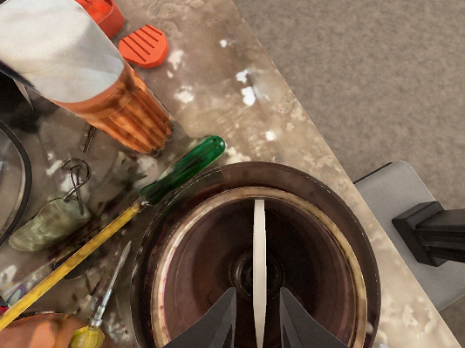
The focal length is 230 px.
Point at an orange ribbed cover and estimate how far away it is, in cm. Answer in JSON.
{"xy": [138, 49], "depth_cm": 25.9}
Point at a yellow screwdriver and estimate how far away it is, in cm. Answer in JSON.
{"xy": [85, 335], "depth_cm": 17.7}
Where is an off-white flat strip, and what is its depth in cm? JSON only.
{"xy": [256, 296], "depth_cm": 17.9}
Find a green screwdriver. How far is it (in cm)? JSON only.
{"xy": [198, 155], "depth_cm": 21.6}
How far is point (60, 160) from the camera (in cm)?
24.1
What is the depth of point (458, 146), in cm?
104.3
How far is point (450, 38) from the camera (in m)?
1.173
